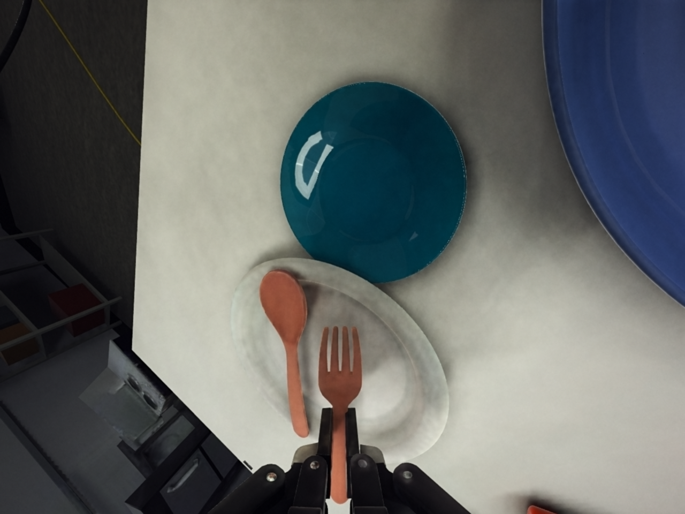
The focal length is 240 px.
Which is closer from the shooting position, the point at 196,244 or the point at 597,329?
the point at 597,329

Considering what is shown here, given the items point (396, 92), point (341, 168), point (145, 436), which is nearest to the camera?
point (396, 92)

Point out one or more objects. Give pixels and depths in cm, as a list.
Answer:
- pink spoon [286,321]: 16.8 cm
- small teal plate [386,224]: 13.1 cm

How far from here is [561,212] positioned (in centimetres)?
10.0

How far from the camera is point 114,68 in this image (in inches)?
48.99

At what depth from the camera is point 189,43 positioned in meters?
0.14

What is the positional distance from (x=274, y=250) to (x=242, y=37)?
12.4 cm

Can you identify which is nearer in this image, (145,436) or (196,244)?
(196,244)

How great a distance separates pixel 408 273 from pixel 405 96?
81 millimetres

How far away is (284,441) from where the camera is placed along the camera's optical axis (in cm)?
27.3

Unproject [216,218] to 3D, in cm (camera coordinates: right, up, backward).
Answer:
(-10.0, 3.0, -19.0)

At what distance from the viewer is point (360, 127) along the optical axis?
117 mm

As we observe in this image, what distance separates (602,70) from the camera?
0.07 m

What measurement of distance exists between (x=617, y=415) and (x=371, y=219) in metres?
0.16

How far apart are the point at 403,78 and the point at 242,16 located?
0.10 metres

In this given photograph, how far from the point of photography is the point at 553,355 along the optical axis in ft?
0.40

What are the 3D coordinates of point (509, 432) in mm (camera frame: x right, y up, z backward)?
(103, -109, -148)

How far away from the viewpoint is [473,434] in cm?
15.9
